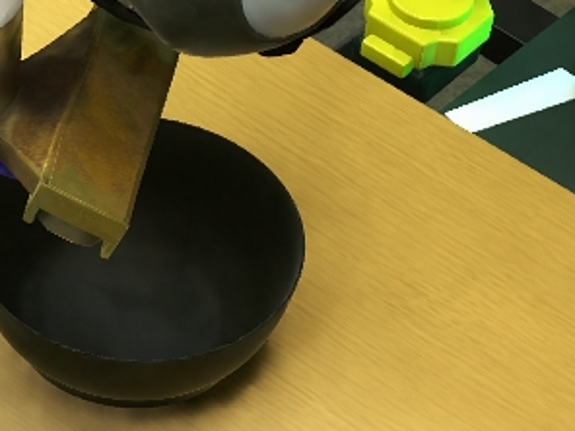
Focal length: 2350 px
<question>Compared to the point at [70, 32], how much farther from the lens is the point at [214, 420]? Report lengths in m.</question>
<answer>I'd say 0.21 m.</answer>
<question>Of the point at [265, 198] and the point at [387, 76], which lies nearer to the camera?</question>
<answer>Pretty sure it's the point at [265, 198].</answer>
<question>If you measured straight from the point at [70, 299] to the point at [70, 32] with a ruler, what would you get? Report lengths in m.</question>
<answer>roughly 0.28 m</answer>
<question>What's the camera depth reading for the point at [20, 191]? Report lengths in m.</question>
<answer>1.22 m or so.</answer>
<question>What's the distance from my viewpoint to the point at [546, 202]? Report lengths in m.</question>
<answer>Close to 1.32 m.</answer>
